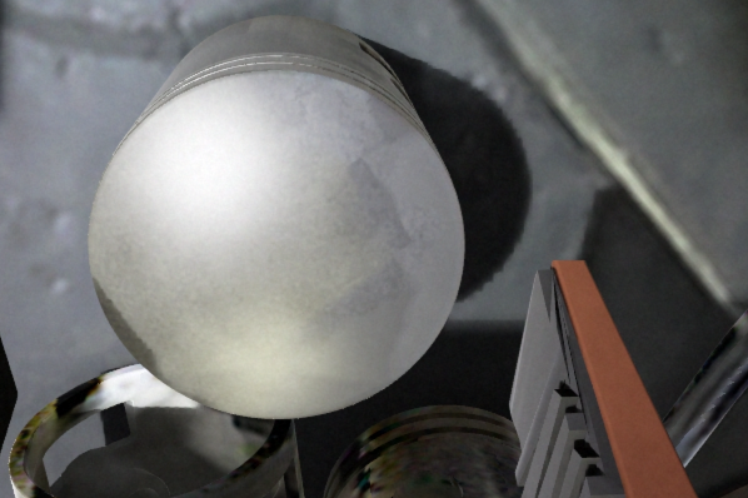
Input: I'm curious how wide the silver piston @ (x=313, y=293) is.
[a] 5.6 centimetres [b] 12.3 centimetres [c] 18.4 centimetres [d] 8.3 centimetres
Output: a
